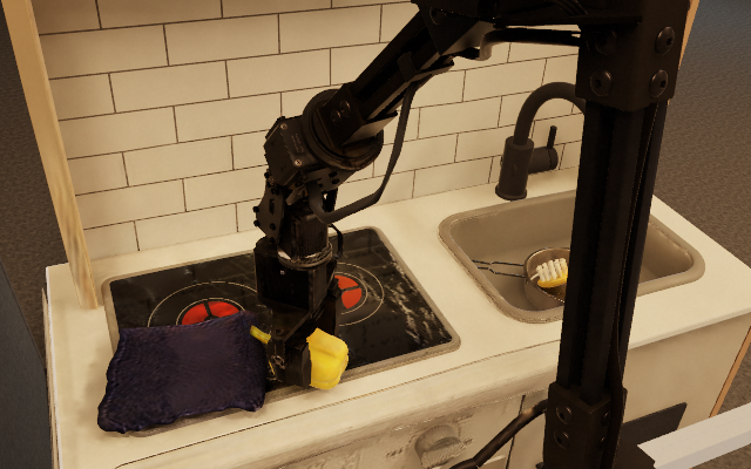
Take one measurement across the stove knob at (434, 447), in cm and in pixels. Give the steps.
True size: about 3.7 cm
Edge pixels: (419, 458), (456, 433)
Size in pixels = sqrt((456 - 419)^2 + (458 - 433)^2) = 45 px
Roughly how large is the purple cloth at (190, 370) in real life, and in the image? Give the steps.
True size: about 12.1 cm
Edge pixels: (106, 383), (266, 359)
Size in pixels = sqrt((266 - 106)^2 + (383 - 359)^2) = 162 px
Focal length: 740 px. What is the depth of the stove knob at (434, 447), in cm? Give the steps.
Depth = focal length * true size / size in pixels = 740 * 3.7 / 45 = 60.8 cm
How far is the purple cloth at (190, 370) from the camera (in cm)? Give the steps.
Depth = focal length * true size / size in pixels = 740 * 12.1 / 162 = 55.3 cm
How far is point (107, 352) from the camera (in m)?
0.609
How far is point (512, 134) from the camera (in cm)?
83.3
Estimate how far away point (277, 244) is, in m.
0.522
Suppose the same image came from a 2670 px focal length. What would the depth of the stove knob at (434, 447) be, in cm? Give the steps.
Depth = focal length * true size / size in pixels = 2670 * 3.7 / 45 = 219.5 cm
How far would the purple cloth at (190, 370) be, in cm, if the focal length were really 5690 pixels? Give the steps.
Depth = focal length * true size / size in pixels = 5690 * 12.1 / 162 = 425.0 cm
